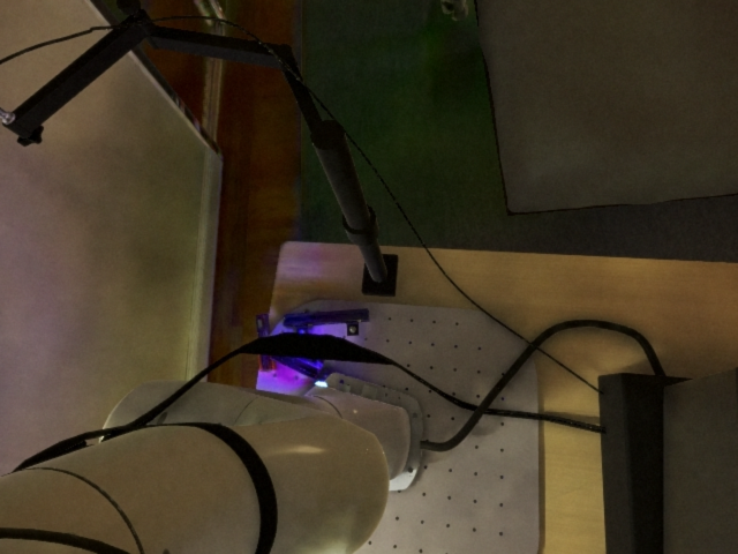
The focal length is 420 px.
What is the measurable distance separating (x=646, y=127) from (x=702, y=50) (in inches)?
11.89

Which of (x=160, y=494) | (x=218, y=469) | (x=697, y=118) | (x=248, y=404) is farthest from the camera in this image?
(x=697, y=118)

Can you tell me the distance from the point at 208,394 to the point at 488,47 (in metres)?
1.528

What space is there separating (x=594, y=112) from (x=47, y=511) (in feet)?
4.460

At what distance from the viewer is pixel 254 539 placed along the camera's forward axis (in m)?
0.248

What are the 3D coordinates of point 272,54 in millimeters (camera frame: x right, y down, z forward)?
(-134, -308, 577)

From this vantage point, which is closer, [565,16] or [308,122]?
[308,122]

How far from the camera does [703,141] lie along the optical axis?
109.0 centimetres

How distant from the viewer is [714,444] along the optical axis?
37.9 cm

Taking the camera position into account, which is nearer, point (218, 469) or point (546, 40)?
point (218, 469)

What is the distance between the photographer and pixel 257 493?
0.255 metres

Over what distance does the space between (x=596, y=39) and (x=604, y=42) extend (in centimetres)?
2.3

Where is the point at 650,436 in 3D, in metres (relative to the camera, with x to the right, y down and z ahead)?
(0.373, 0.211, 0.548)

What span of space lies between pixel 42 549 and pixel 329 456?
0.840ft

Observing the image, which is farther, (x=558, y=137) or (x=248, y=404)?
(x=558, y=137)

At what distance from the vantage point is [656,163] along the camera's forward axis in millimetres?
1123

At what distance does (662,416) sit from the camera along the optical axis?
55.3cm

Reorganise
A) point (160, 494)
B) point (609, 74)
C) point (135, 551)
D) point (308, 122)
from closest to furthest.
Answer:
point (135, 551) → point (160, 494) → point (308, 122) → point (609, 74)

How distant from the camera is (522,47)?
1235mm

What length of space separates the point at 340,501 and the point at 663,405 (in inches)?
19.07

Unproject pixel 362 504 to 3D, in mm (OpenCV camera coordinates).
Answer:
(-5, 169, 308)

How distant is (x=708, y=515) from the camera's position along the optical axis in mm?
380

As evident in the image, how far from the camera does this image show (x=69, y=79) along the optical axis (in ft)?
1.912
